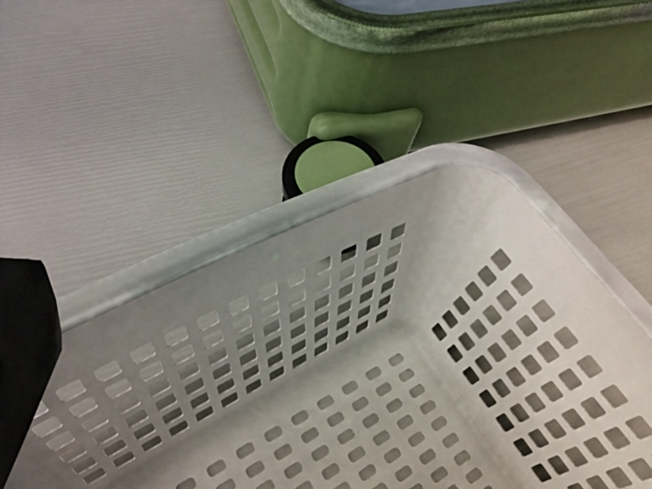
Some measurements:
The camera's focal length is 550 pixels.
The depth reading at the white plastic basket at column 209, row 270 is 7.7 inches.
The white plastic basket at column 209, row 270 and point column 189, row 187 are 6.1 inches apart.
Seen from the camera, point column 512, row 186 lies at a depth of 9.1 inches.
